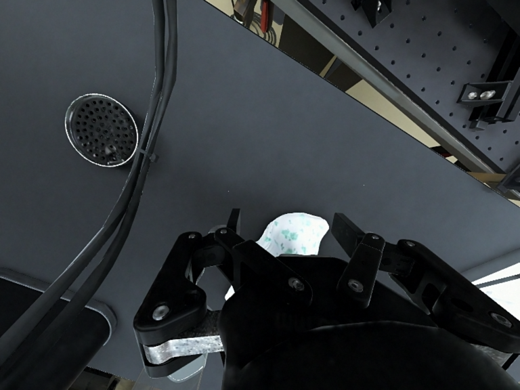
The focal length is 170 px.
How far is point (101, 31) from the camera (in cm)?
22.2
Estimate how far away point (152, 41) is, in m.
0.226
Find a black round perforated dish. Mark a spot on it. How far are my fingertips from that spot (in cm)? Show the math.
Where the fingertips would meet: pixel (285, 214), depth: about 17.0 cm
Black round perforated dish: pixel (110, 136), depth: about 22.2 cm
Ahead = object depth - fingertip depth = 22.2 - 17.0 = 5.2 cm
Right of the fingertips: about -22.1 cm
Down from the fingertips: about -9.5 cm
Straight-line distance = sqrt(ahead^2 + right^2 + down^2) = sqrt(5.2^2 + (-22.1)^2 + (-9.5)^2) = 24.6 cm
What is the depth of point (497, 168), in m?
0.276
